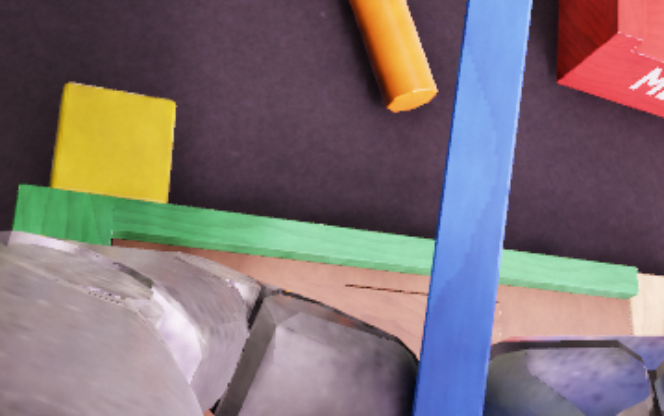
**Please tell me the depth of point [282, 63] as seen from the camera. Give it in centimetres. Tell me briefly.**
Point [282, 63] has a depth from the camera of 35.5 cm.

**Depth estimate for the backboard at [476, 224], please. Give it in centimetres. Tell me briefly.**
From the viewpoint of this photo, the backboard at [476, 224] is 9.9 cm away.

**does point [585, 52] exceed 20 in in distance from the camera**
No.

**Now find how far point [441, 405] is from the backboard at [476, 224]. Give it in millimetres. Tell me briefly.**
The 3D distance between the backboard at [476, 224] and point [441, 405] comes to 19 mm.

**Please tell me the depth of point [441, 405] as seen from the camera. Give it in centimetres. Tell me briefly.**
The distance between the lens and point [441, 405] is 9.7 cm.

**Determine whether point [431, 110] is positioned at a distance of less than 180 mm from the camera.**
No.

